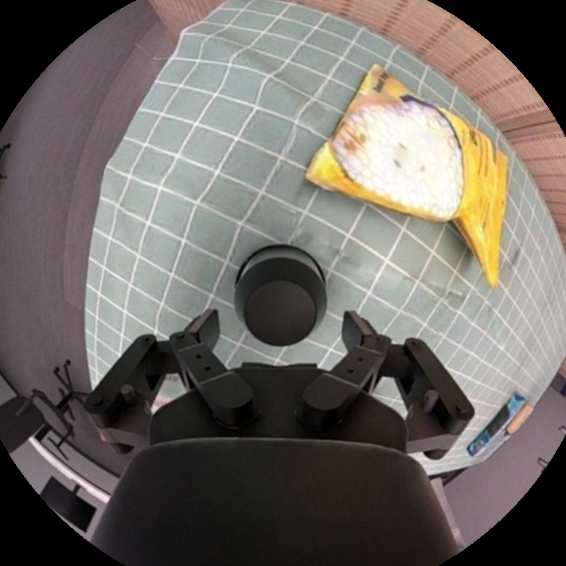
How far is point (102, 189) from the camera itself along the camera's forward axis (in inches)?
7.19

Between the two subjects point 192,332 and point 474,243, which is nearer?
point 192,332

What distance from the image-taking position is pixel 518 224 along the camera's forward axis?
190mm

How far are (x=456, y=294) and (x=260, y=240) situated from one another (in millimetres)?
246

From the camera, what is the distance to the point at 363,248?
205 mm

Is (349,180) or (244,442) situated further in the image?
(349,180)

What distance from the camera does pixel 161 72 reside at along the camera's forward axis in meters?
0.14

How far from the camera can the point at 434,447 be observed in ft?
0.16

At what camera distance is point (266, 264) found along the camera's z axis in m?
0.15

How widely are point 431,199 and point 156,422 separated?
0.694ft

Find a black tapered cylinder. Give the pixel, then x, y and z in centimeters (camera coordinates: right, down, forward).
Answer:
(287, 295), at (0.3, 0.8, 14.1)

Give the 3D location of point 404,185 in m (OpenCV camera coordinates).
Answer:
(0.093, -0.074, 0.140)

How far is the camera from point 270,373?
0.08 metres

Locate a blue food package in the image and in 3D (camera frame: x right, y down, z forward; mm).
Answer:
[473,446], at (524, 447, 320)

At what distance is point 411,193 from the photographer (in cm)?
14.0

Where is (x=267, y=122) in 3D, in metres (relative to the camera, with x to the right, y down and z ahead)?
(-0.015, -0.153, 0.172)

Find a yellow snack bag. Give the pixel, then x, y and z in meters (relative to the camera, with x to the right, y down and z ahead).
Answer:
(459, 174), at (0.156, -0.096, 0.134)

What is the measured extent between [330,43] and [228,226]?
0.25m

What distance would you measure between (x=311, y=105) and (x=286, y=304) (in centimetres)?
18.9
